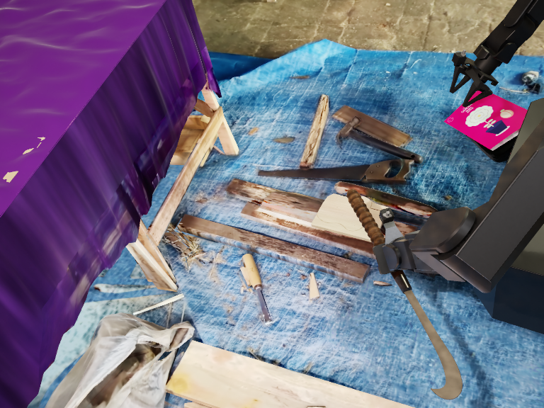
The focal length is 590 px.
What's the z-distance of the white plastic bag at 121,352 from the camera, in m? 1.30
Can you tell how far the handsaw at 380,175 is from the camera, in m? 1.78
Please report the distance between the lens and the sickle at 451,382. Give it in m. 1.15
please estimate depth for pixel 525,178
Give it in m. 0.87
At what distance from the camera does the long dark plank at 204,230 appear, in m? 1.77
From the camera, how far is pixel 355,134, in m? 1.92
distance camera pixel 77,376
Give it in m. 1.32
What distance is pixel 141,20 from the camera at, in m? 1.42
